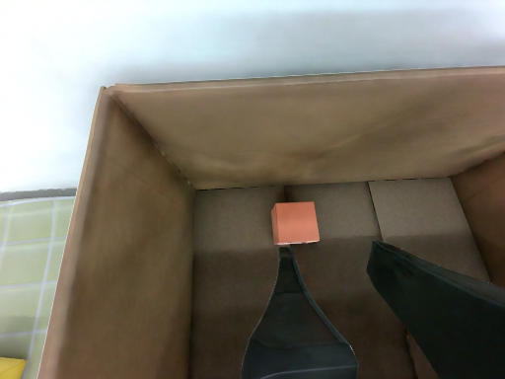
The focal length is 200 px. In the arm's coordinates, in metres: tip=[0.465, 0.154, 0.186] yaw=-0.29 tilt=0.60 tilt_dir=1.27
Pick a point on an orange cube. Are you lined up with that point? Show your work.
Orange cube: at (300, 214)
Where the gripper would land, going straight down: (292, 256)
Error right in the image ≈ 0.002 m
Error up in the image ≈ 0.035 m
Image right, in the arm's axes = (cos(yaw), sin(yaw)) = (cos(-0.29), sin(-0.29)) = (0.958, -0.286)
Image up, in the arm's axes = (-sin(yaw), cos(yaw)) = (0.286, 0.958)
Move = error right × image right + error up × image up = 0.002 × (0.958, -0.286) + 0.035 × (0.286, 0.958) = (0.012, 0.033) m
Goal = tip + move = (0.465, 0.154) + (0.012, 0.033) = (0.477, 0.187) m
Distance to move = √(0.012² + 0.033²) = 0.035 m
Lined up (within 0.02 m)? 0.035 ≥ 0.02, so no
